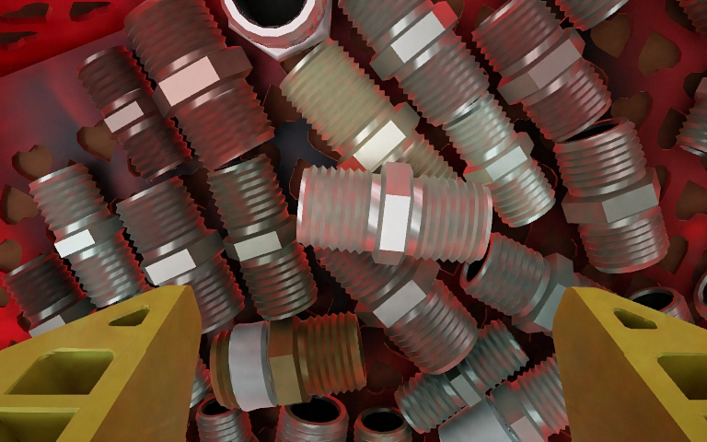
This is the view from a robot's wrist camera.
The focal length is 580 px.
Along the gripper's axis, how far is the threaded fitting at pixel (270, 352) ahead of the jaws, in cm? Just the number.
1.6
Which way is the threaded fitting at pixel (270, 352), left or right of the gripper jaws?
left
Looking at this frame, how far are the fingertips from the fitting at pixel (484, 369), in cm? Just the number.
6.4
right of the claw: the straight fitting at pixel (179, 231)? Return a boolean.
false
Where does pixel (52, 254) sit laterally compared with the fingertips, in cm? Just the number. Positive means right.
-8.8
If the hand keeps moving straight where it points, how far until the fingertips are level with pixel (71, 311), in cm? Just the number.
2.7
